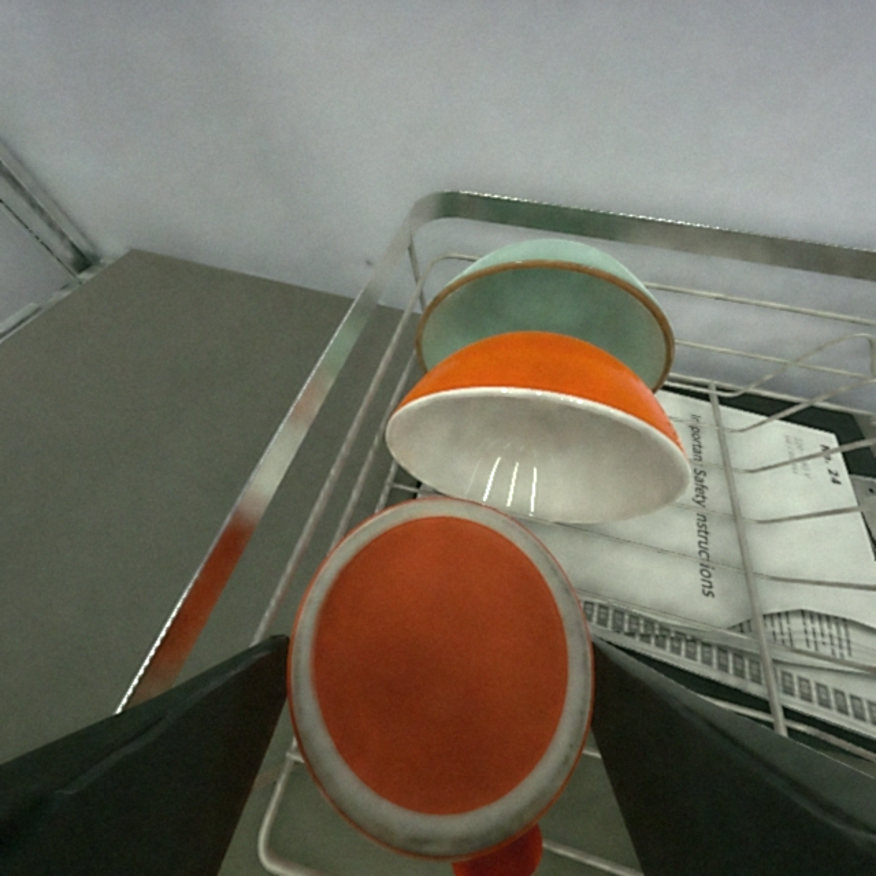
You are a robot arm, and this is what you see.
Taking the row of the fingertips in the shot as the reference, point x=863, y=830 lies below it.
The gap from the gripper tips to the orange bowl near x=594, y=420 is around 12.3 cm.
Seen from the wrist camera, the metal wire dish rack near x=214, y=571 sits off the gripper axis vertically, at 1.7 cm up.
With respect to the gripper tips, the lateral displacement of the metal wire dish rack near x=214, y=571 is 5.9 cm to the left.
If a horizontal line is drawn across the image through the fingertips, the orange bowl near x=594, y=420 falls above it.
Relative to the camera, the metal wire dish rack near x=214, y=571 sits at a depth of 9.2 cm.
